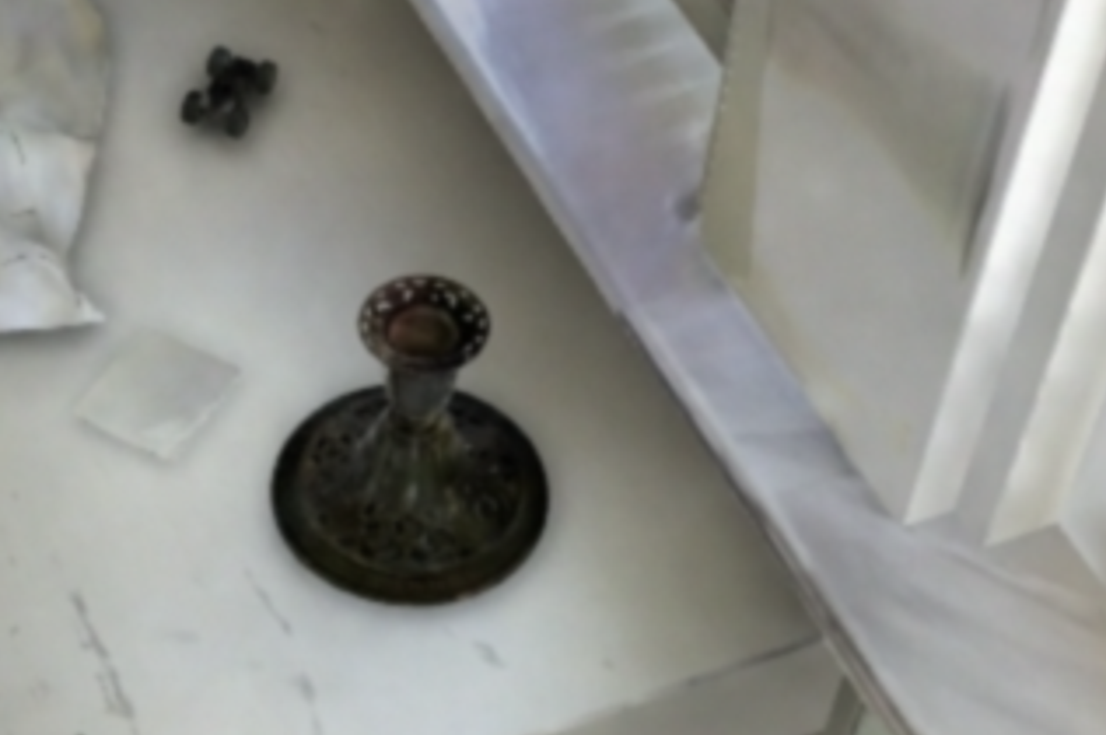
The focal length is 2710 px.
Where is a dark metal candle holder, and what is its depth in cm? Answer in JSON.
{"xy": [428, 351], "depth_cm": 87.9}
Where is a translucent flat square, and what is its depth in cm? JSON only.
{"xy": [176, 383], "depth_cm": 94.6}
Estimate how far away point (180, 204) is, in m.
1.006
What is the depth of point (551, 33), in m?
0.968
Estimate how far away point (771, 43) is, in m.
0.816
